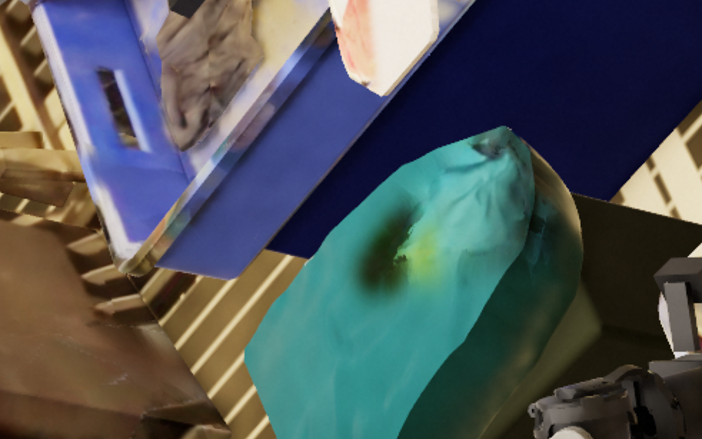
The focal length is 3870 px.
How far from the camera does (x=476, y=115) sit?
141.96 inches

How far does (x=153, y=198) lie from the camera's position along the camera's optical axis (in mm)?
3650

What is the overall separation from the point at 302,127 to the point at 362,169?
0.448 feet

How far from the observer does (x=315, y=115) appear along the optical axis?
11.426 feet

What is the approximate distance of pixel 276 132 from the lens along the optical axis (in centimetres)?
348.2

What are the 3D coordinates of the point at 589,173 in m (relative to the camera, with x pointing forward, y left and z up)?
(3.731, -0.231, 0.044)

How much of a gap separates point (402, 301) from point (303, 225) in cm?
46.5

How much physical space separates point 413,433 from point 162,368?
1.051 metres

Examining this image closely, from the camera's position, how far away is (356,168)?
360.6cm

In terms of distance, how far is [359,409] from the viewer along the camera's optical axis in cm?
321.1

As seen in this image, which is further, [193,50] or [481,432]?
[193,50]

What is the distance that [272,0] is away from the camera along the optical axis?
3653 millimetres

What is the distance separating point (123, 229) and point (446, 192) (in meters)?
0.495

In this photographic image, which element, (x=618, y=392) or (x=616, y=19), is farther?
(x=616, y=19)

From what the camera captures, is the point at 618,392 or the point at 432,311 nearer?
the point at 618,392

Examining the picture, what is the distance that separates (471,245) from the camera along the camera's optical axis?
10.372 feet

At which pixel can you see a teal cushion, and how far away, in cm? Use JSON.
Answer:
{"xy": [392, 309], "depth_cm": 319.7}

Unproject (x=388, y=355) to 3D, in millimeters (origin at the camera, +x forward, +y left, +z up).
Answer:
(3192, -31, -112)
